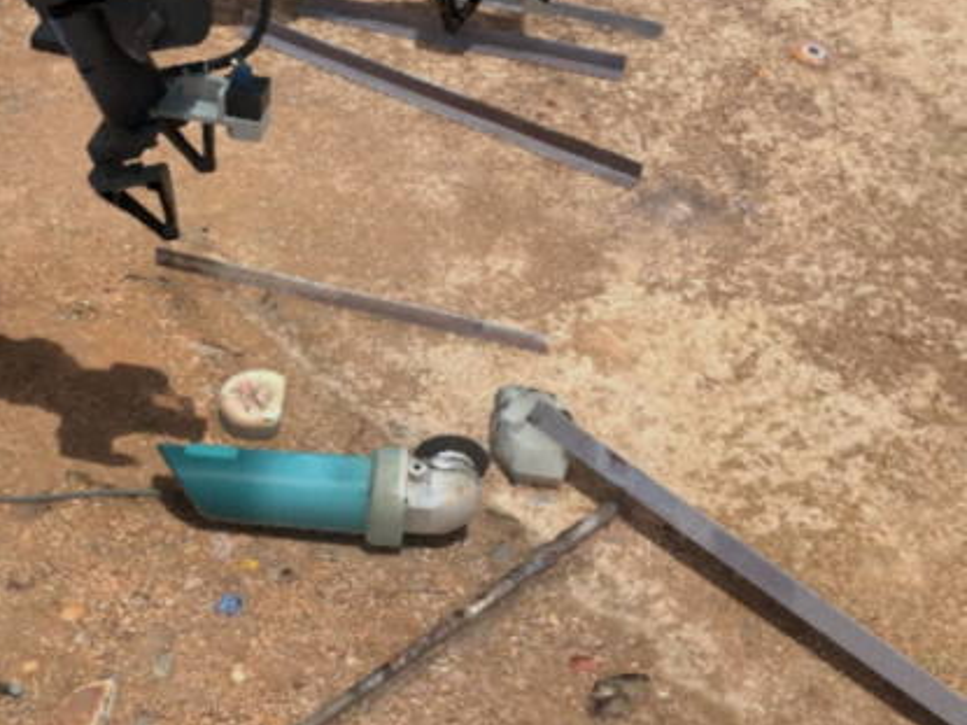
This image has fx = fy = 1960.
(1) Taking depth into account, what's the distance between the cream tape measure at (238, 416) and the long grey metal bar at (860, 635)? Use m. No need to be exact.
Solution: 0.6 meters.
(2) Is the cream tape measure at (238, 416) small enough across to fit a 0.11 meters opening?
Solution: Yes.
